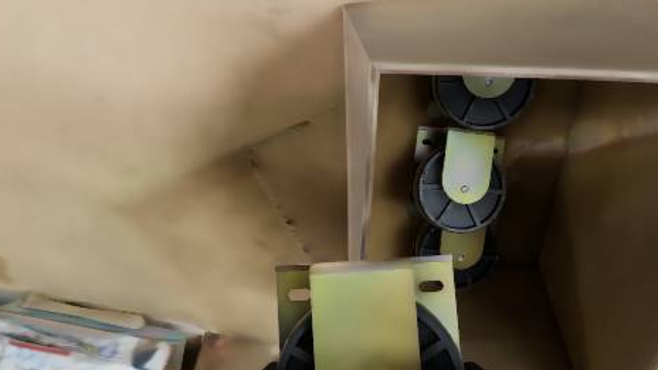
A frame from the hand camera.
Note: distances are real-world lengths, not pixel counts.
[request] The spot at pixel x=497, y=187 and the spot at pixel x=478, y=285: distance?
[reply] approx. 82 millimetres
[request] What's the depth to the spot at pixel x=478, y=285?
[reply] approx. 319 millimetres
[request] 170 millimetres: is the spot at pixel x=397, y=292 farther than that from the camera? Return a boolean.
[reply] false
[request] Order the spot at pixel x=489, y=48 and the spot at pixel x=44, y=357 by distance to the camera: which is closest?
[reply] the spot at pixel x=489, y=48
[request] What's the z-distance of the spot at pixel x=497, y=187 from the camera?
[reply] approx. 270 millimetres
